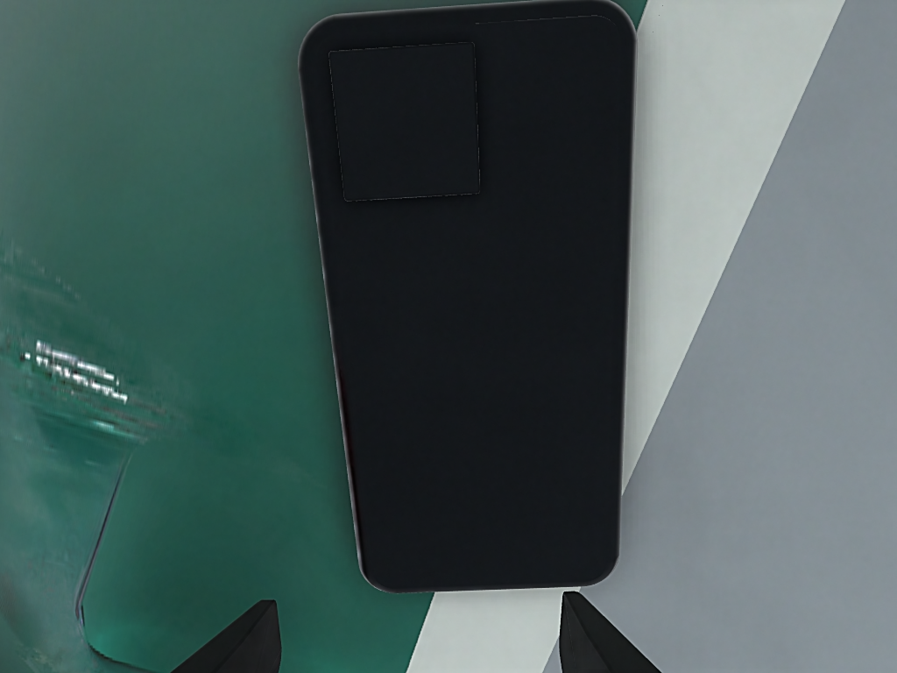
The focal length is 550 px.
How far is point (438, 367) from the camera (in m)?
0.151
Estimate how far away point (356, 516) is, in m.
0.167
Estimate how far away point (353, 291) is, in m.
0.145
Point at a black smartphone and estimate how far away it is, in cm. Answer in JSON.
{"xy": [488, 131], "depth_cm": 13.3}
